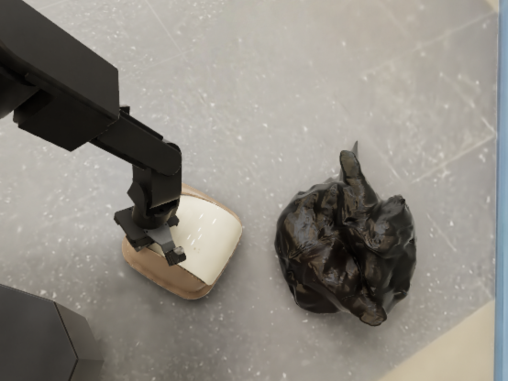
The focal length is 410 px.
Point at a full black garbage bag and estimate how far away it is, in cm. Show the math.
Pixel: (326, 243)
Endpoints: (301, 190), (395, 306)
Span in pixels = √((395 - 301)² + (306 - 190)²) = 149 px
Actual span ≈ 28.2 cm
Distance from the camera = focal length × actual span / span in pixels = 410 × 28.2 / 149 = 77.6 cm
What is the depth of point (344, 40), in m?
1.080
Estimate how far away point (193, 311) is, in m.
0.816
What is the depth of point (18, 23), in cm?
39.7
